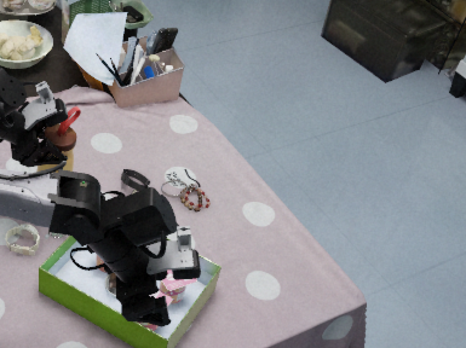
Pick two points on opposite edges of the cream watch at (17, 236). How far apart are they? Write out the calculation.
Actual size ≈ 7.1 cm
Endpoints: (6, 233), (39, 243)
Size in pixels = √((39 − 6)² + (243 − 233)²) = 34 px
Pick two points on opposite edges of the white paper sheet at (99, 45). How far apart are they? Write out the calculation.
Actual size ≈ 13.8 cm
Endpoints: (65, 40), (120, 49)
Size in pixels = √((120 − 65)² + (49 − 40)²) = 56 px
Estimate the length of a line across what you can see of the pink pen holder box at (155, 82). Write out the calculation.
Actual size ≈ 19.2 cm
Endpoints: (117, 106), (185, 65)
Size in pixels = √((185 − 117)² + (106 − 65)²) = 79 px
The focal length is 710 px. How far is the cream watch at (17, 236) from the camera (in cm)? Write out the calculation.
Depth = focal length × actual size / size in pixels = 710 × 7.1 / 34 = 148.3 cm
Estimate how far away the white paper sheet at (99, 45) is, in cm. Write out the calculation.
Depth = focal length × actual size / size in pixels = 710 × 13.8 / 56 = 175.0 cm
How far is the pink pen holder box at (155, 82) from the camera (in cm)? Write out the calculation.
Depth = focal length × actual size / size in pixels = 710 × 19.2 / 79 = 172.6 cm
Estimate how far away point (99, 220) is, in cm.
95.3
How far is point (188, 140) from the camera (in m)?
1.705
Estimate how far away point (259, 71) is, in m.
2.710
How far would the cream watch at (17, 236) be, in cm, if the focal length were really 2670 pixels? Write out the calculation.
Depth = focal length × actual size / size in pixels = 2670 × 7.1 / 34 = 557.6 cm
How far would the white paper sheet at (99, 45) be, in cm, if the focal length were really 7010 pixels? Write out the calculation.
Depth = focal length × actual size / size in pixels = 7010 × 13.8 / 56 = 1727.5 cm
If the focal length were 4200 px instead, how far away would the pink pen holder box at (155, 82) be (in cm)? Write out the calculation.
Depth = focal length × actual size / size in pixels = 4200 × 19.2 / 79 = 1020.8 cm
